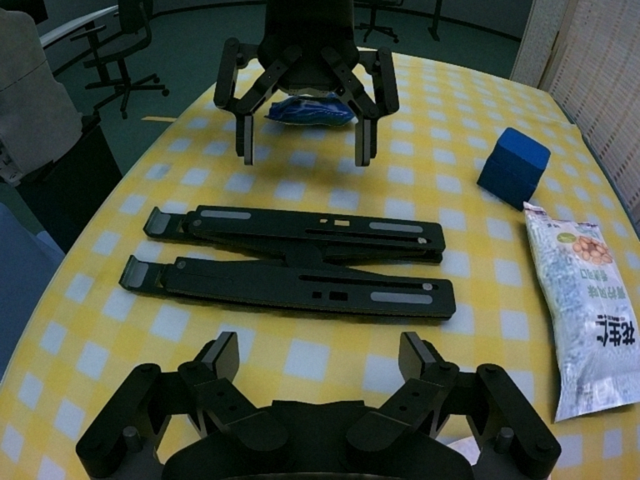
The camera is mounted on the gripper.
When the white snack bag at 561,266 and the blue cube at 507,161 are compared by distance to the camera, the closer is the white snack bag.
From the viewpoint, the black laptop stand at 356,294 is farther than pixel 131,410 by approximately 0.139 m.
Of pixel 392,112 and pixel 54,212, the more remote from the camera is pixel 54,212.
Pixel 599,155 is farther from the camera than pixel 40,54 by 0.176 m.
